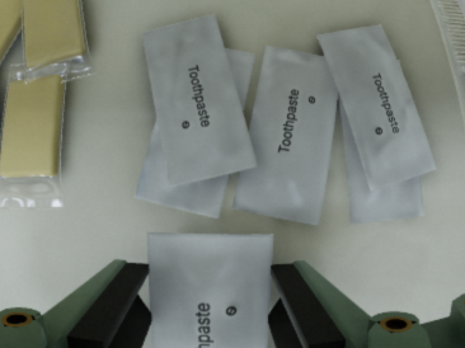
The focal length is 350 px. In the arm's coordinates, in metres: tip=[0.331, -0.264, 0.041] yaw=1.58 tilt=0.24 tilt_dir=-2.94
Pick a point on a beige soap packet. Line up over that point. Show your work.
Beige soap packet: pixel (31, 130)
Going straight down, the gripper lands at: (215, 278)
Gap right in the image ~ -0.091 m
Gap up in the image ~ 0.066 m
Image right, in the arm's axes = (cos(yaw), sin(yaw)) = (cos(1.58), sin(1.58)) = (-0.009, 1.000)
Image up, in the arm's axes = (-sin(yaw), cos(yaw)) = (-1.000, -0.009)
Move = gap right * image right + gap up * image up = -0.091 * (-0.009, 1.000) + 0.066 * (-1.000, -0.009) = (-0.065, -0.092) m
Goal = tip + move = (0.331, -0.264) + (-0.065, -0.092) = (0.266, -0.356) m
Length of the move = sqrt((-0.065)**2 + (-0.092)**2) = 0.113 m
Lined up before the move (within 0.02 m)? 0.113 >= 0.02, so no
